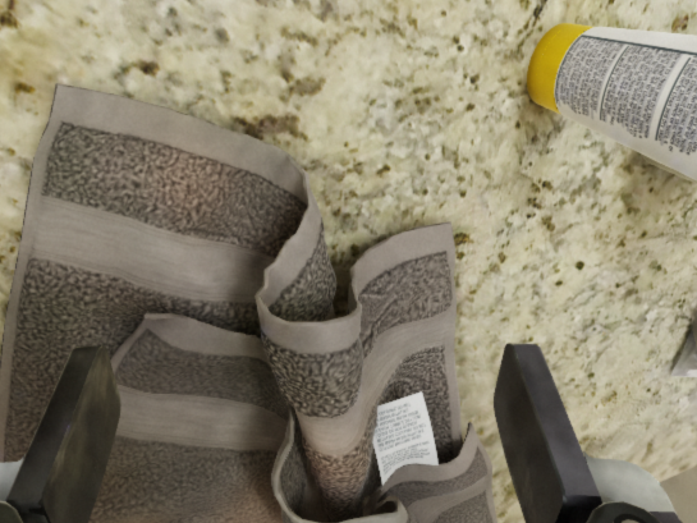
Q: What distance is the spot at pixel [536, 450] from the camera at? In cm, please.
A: 11.8
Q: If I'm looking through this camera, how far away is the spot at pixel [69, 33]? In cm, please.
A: 26.0
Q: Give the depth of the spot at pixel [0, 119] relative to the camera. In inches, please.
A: 10.5
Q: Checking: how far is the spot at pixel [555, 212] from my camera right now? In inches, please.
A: 15.2
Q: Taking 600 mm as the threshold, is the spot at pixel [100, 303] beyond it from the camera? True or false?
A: False.
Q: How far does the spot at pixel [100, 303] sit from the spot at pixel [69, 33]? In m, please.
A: 0.129
